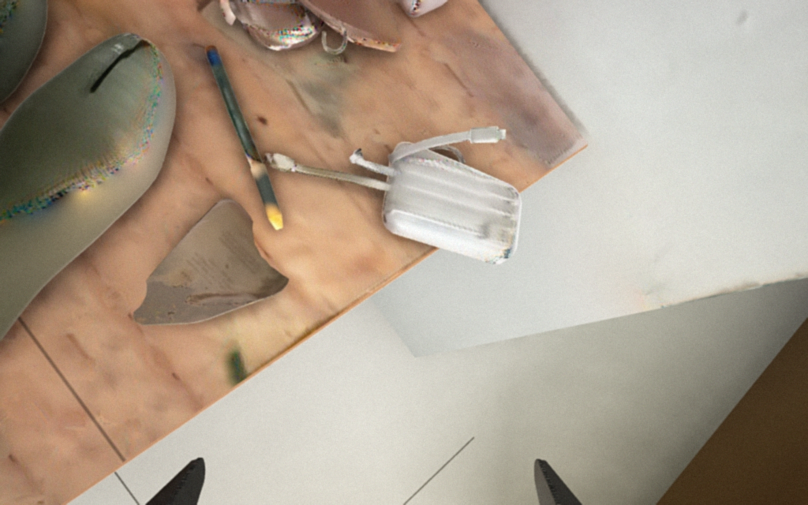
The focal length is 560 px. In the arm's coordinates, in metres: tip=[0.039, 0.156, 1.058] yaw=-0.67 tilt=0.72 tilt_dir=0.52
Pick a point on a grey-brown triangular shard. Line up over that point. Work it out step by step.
Grey-brown triangular shard: at (232, 277)
Spot straight below the gripper: (238, 416)
Offset right in the image ≈ -0.038 m
Offset up in the image ≈ 0.090 m
Image right, in the arm's axes = (cos(yaw), sin(yaw)) = (cos(-0.67), sin(-0.67)) = (0.784, -0.621)
Image up, in the arm's axes = (-sin(yaw), cos(yaw)) = (0.621, 0.784)
Move = offset right * image right + offset up * image up = -0.038 * (0.784, -0.621) + 0.090 * (0.621, 0.784) = (0.026, 0.094) m
Goal = tip + move = (0.039, 0.156) + (0.026, 0.094) = (0.065, 0.250) m
Distance to move = sqrt(0.026^2 + 0.094^2) = 0.098 m
Lined up already (within 0.02 m)? 0.098 >= 0.02, so no
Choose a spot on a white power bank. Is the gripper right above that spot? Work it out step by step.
White power bank: at (417, 176)
Spot straight below the gripper: (238, 416)
Offset right in the image ≈ 0.078 m
Offset up in the image ≈ 0.166 m
Image right, in the arm's axes = (cos(yaw), sin(yaw)) = (cos(-0.67), sin(-0.67)) = (0.784, -0.621)
Image up, in the arm's axes = (-sin(yaw), cos(yaw)) = (0.621, 0.784)
Move = offset right * image right + offset up * image up = 0.078 * (0.784, -0.621) + 0.166 * (0.621, 0.784) = (0.164, 0.082) m
Goal = tip + move = (0.039, 0.156) + (0.164, 0.082) = (0.203, 0.238) m
Distance to move = sqrt(0.164^2 + 0.082^2) = 0.183 m
Lined up (within 0.02 m)? 0.183 >= 0.02, so no
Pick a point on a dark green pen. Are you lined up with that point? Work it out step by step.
Dark green pen: at (262, 181)
Spot straight below the gripper: (238, 416)
Offset right in the image ≈ -0.024 m, ignoring height (the point only appears right of the landing spot because of the viewpoint)
Offset up in the image ≈ 0.153 m
Image right, in the arm's axes = (cos(yaw), sin(yaw)) = (cos(-0.67), sin(-0.67)) = (0.784, -0.621)
Image up, in the arm's axes = (-sin(yaw), cos(yaw)) = (0.621, 0.784)
Move = offset right * image right + offset up * image up = -0.024 * (0.784, -0.621) + 0.153 * (0.621, 0.784) = (0.076, 0.135) m
Goal = tip + move = (0.039, 0.156) + (0.076, 0.135) = (0.115, 0.291) m
Distance to move = sqrt(0.076^2 + 0.135^2) = 0.155 m
Lined up (within 0.02 m)? 0.155 >= 0.02, so no
